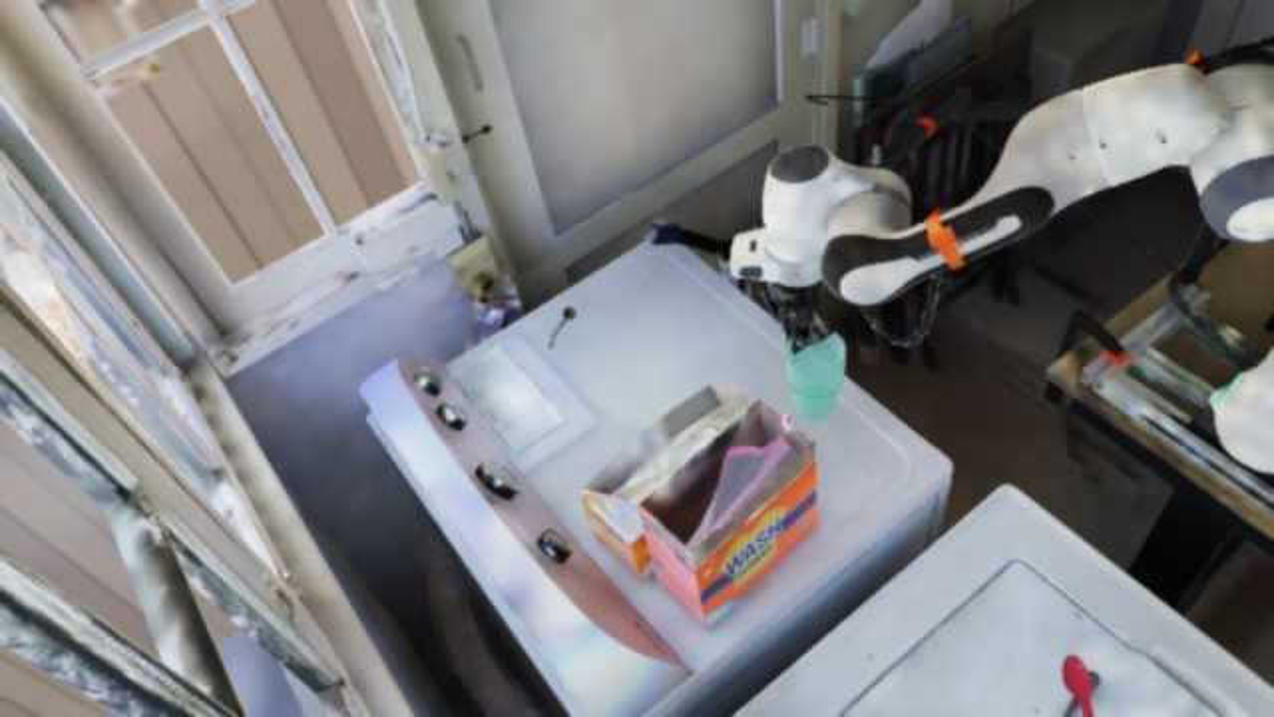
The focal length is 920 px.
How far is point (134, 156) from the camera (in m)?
1.27
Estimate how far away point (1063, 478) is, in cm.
234.7
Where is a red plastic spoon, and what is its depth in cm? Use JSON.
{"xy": [1081, 682], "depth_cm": 114.7}
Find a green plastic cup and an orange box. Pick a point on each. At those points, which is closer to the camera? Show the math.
Green plastic cup: at (823, 361), depth ≈ 140.4 cm
Orange box: at (671, 478), depth ≈ 118.7 cm
Compare the depths: 118.7 < 140.4
Closer: orange box
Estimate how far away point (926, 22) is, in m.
2.11
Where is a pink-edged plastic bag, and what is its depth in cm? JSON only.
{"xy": [739, 480], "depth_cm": 124.0}
